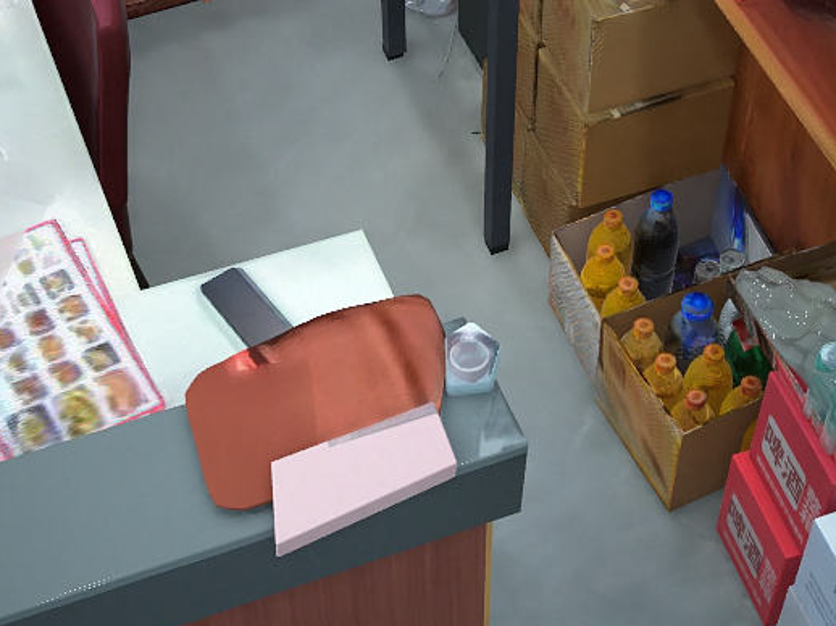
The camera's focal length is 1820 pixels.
What's the grasp width for the pale pink block? Roughly is fine.
0.1 metres
How much length does the pale pink block have?
a) 0.4 metres b) 0.7 metres c) 0.1 metres d) 0.2 metres
d
Of the brown carton at x=628, y=137 and the pale pink block, which lies nearer to the camera?
a) the brown carton b) the pale pink block
b
Can you measure the pale pink block at x=410, y=452 to the brown carton at x=628, y=137?
a) 2.4 metres b) 0.8 metres c) 1.4 metres d) 4.2 metres
c
